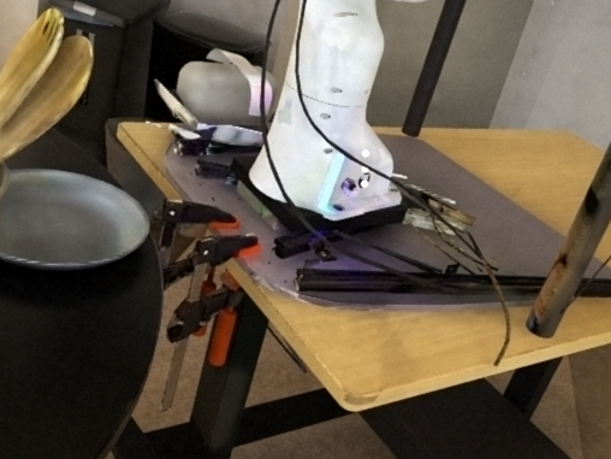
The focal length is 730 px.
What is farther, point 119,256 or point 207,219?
point 207,219

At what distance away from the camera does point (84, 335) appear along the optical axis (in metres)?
0.659

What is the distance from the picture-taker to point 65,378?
60.6 centimetres

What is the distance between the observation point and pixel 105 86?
2168 millimetres

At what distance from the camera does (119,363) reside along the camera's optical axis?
0.639m

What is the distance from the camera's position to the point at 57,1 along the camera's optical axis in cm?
205.2

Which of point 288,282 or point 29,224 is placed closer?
point 29,224

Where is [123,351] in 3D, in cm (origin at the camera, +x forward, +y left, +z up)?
(65.4, 16.2, -10.9)

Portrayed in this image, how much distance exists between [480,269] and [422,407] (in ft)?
2.361

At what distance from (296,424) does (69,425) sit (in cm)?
110.2

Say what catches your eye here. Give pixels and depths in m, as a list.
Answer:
- gray plate (88, 231): 0.804 m

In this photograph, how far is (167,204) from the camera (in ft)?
2.930

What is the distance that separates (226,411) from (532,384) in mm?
901

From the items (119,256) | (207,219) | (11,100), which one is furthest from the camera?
(207,219)

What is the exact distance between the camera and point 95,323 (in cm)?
67.7

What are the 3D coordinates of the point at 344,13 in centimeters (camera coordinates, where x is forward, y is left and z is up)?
(88.7, -4.7, 25.9)

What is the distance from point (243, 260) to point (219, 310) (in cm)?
7.8

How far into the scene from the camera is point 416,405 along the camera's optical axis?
1.627 metres
